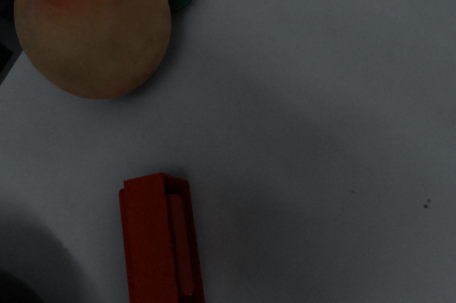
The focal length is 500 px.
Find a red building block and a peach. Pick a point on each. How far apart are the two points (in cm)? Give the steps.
Red building block: pixel (156, 231), depth ~ 21.6 cm
Peach: pixel (77, 1), depth ~ 20.5 cm
Gap across the image ~ 10.2 cm
Depth gap = 21.6 - 20.5 = 1.1 cm
Total distance = sqrt(gap across the image**2 + depth gap**2) = sqrt(10.2**2 + 1.1**2) = 10.3 cm
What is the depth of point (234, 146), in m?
0.24
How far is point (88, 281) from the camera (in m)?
0.26
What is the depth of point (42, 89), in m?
0.29
